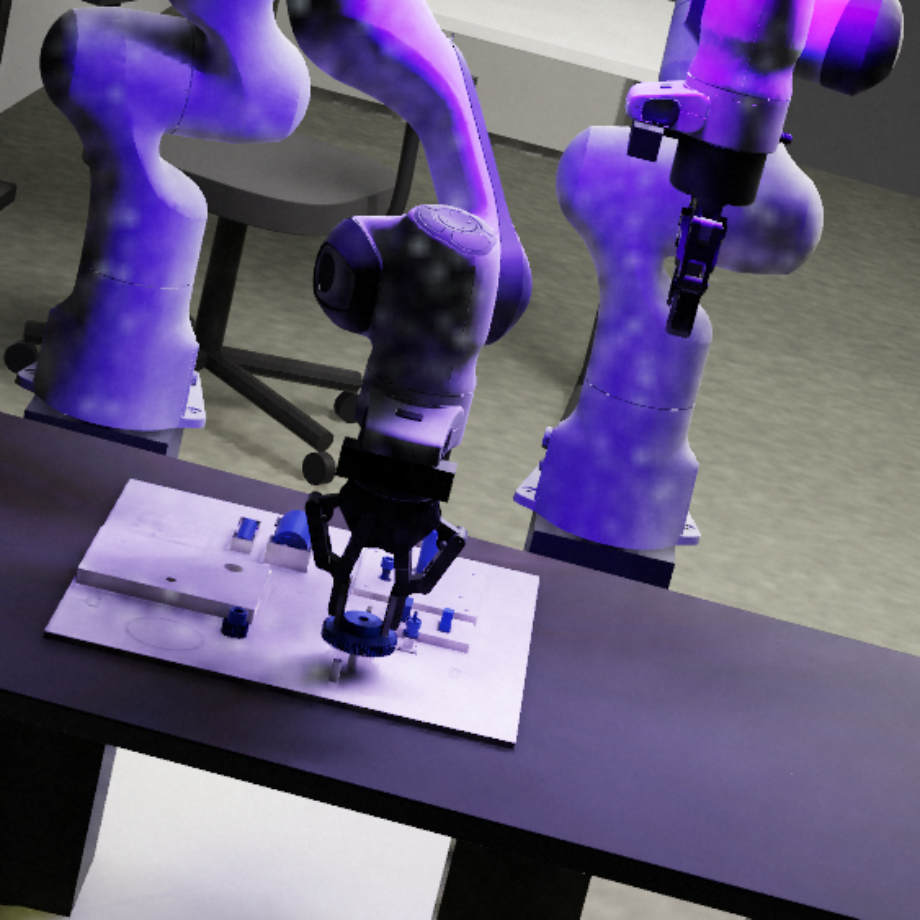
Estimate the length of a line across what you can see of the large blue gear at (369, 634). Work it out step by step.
Real size ≈ 6.2 cm
Edge pixels: (322, 625), (397, 640)
Size in the image = √((397 − 322)² + (640 − 625)²) = 76 px
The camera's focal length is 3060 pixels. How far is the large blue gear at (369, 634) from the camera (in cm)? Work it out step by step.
Distance from the camera = focal length × real size ÷ size in the image = 3060 × 6.2 ÷ 76 = 249.6 cm
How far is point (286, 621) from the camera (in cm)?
255.8
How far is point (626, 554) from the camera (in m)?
2.947
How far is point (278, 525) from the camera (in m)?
2.699
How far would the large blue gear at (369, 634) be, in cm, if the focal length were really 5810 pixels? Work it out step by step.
Distance from the camera = focal length × real size ÷ size in the image = 5810 × 6.2 ÷ 76 = 474.0 cm
